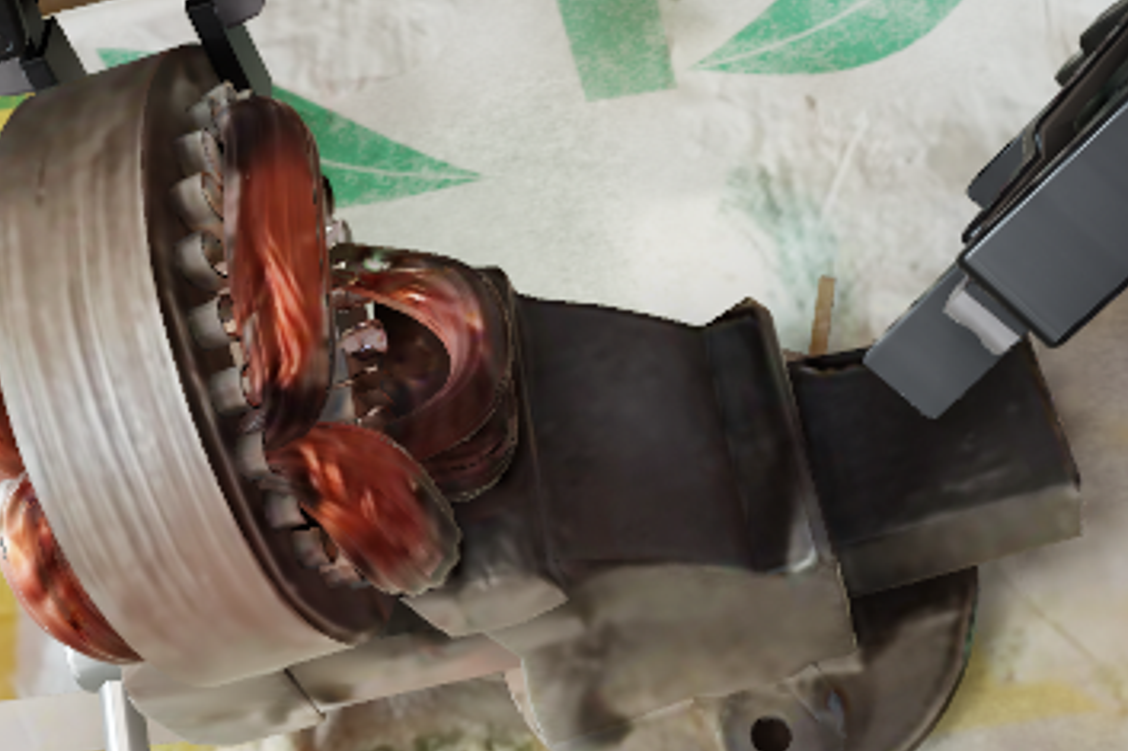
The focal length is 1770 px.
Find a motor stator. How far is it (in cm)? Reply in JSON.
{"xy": [244, 532], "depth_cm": 36.7}
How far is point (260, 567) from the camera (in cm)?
37.1
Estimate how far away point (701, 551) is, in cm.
49.6
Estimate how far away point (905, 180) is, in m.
0.678
